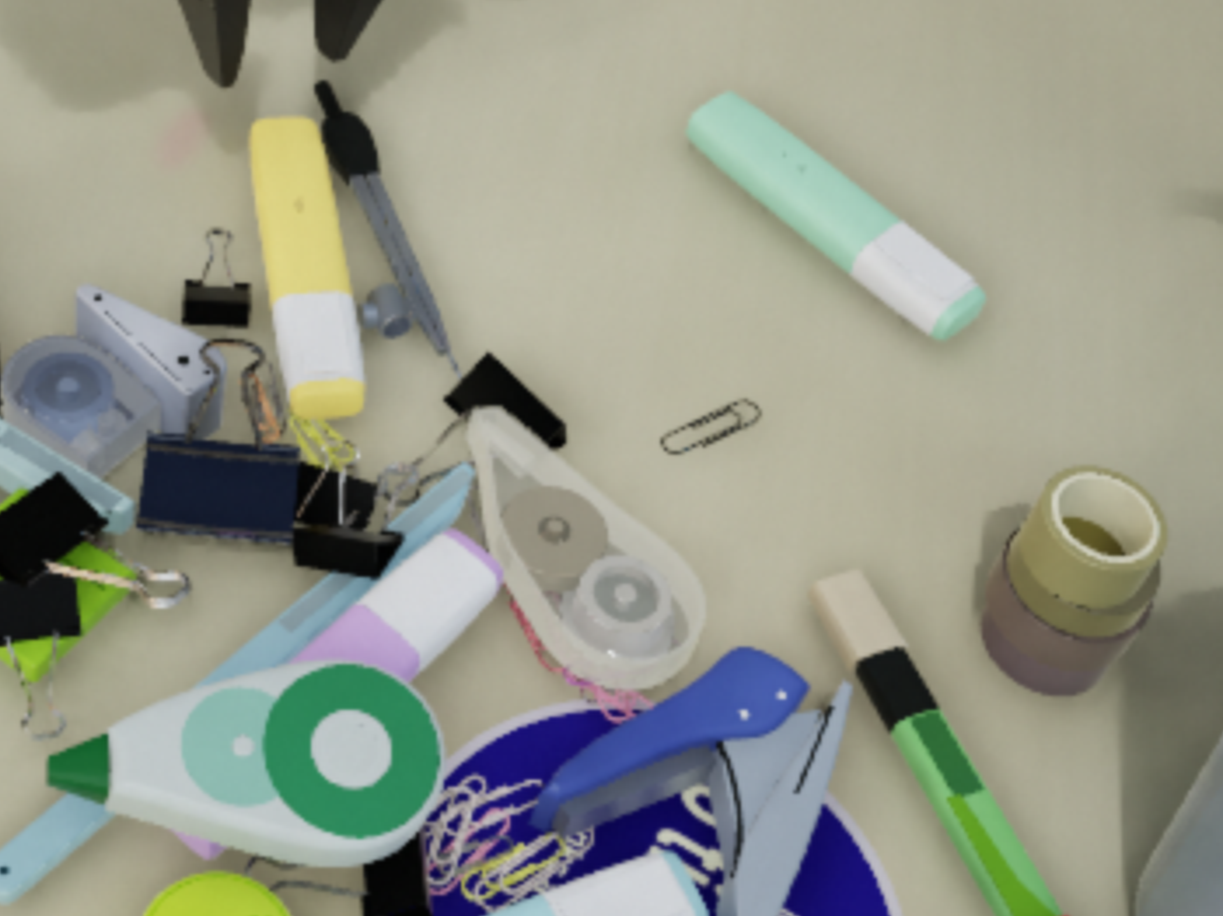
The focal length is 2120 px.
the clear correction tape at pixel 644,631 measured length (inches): 3
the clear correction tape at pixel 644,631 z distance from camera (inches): 22
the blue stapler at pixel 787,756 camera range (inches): 21
